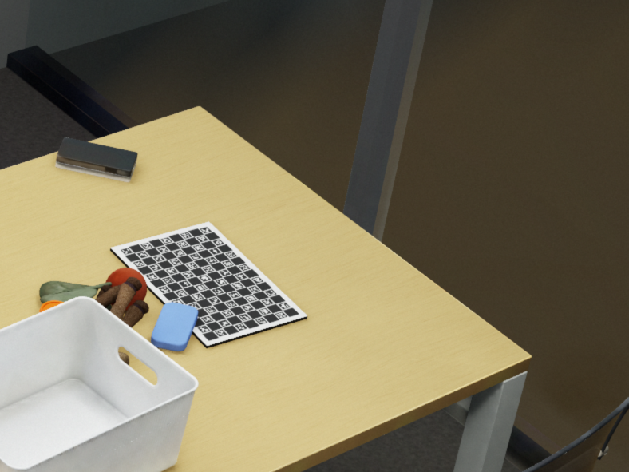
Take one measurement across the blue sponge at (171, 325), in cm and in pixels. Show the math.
Physical size ≈ 6.4 cm
Endpoints: (157, 320), (191, 333)
Apparent size = √((191 − 157)² + (333 − 320)²) = 36 px
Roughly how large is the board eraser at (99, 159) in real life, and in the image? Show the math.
Physical size ≈ 14.5 cm
Endpoints: (58, 151), (134, 167)
Apparent size = √((134 − 58)² + (167 − 151)²) = 78 px
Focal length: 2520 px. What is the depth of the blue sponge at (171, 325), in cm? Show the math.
Distance from the camera = focal length × physical size ÷ apparent size = 2520 × 6.4 ÷ 36 = 448.0 cm
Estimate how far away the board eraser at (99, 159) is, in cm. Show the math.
Distance from the camera = focal length × physical size ÷ apparent size = 2520 × 14.5 ÷ 78 = 468.5 cm
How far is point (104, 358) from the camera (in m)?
4.08
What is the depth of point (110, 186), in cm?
464.5
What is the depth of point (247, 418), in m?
4.14
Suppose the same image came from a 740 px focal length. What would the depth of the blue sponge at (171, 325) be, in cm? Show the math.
Distance from the camera = focal length × physical size ÷ apparent size = 740 × 6.4 ÷ 36 = 131.6 cm
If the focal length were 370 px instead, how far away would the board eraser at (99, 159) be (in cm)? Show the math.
Distance from the camera = focal length × physical size ÷ apparent size = 370 × 14.5 ÷ 78 = 68.8 cm
